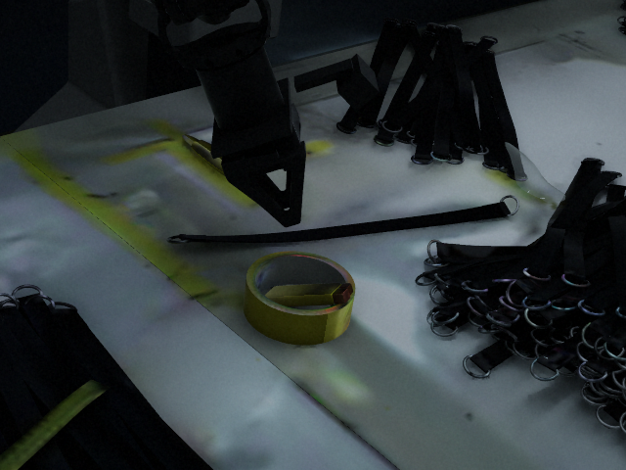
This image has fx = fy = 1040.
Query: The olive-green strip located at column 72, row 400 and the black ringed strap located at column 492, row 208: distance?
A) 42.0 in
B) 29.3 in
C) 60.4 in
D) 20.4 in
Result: D
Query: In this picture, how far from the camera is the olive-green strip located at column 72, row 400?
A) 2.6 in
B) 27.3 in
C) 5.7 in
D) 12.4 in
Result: B
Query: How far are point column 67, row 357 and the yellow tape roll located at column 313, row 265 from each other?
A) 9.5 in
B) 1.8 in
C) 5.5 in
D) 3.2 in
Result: A
